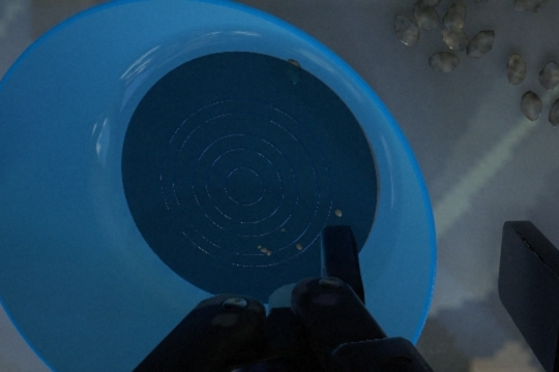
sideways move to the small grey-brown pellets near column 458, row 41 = 0.4 inches right.
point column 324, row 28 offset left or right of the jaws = 0.9 inches left.
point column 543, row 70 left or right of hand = Right.
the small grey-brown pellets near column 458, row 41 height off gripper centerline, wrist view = 2.0 inches up.
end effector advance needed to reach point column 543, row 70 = 0.7 inches.
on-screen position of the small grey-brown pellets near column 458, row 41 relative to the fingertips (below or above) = Above.
